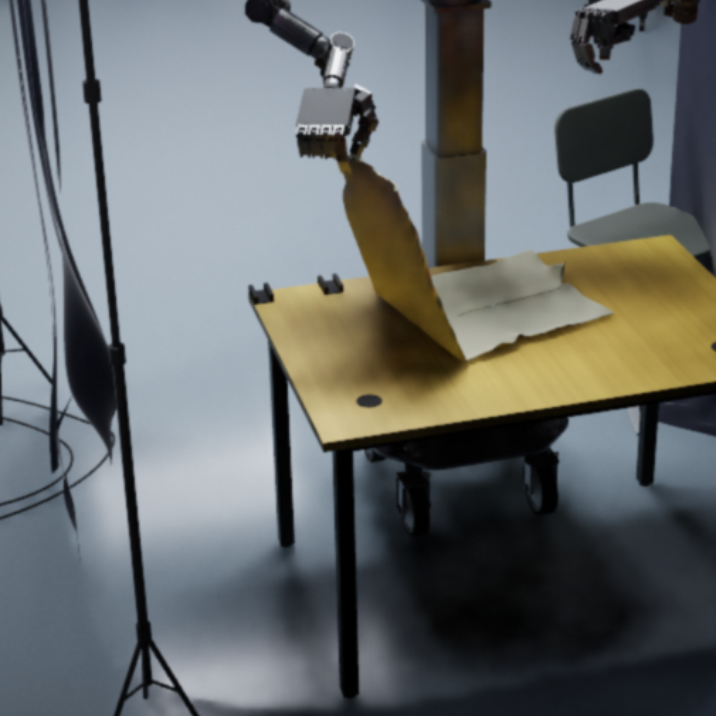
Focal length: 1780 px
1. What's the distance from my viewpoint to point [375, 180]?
That's 4.15 m.
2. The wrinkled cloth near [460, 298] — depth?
The camera is 4.55 m from the wrinkled cloth near [460, 298].
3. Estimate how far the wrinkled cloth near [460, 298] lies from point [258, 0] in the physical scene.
Around 0.90 m.
